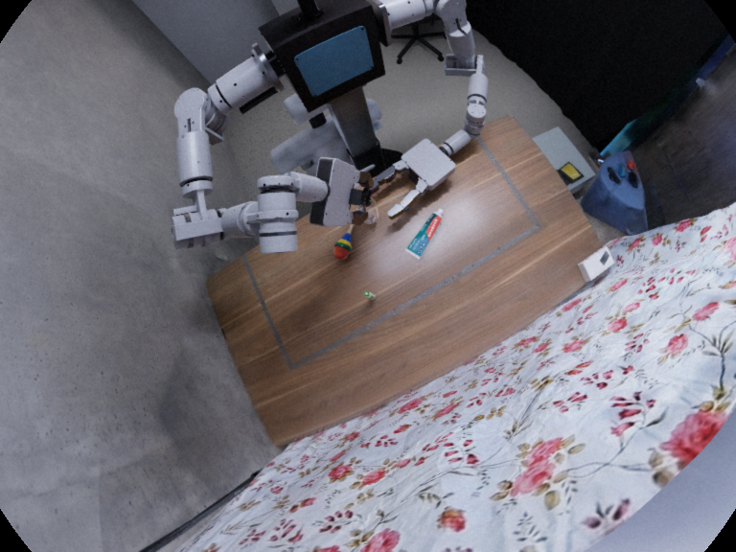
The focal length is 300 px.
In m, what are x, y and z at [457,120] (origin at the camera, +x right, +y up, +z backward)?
(0.678, 1.178, -1.993)

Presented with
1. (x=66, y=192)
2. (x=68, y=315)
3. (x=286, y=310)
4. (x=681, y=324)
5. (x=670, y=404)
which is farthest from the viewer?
(x=286, y=310)

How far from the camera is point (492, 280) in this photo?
0.961 meters

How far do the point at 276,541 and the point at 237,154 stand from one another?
2.636 m

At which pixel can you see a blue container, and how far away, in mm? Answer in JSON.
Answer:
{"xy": [626, 211], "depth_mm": 1317}

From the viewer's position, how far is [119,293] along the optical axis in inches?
26.58

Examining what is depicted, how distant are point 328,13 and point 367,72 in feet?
0.805

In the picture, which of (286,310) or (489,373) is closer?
(489,373)

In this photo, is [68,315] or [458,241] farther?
[458,241]

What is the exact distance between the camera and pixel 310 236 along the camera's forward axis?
1096mm

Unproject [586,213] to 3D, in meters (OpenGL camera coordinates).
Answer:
(1.567, 0.451, -1.730)

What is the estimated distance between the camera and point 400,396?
95.6 centimetres

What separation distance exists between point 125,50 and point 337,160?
1.841 meters

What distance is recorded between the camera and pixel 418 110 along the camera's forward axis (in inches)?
80.99

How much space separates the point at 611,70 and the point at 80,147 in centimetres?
276.0

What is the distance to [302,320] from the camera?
3.453 ft

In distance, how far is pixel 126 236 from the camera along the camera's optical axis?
79.3cm

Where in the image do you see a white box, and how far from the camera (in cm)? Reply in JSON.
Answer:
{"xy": [600, 265], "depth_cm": 85.1}

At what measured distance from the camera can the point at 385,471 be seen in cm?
49.8
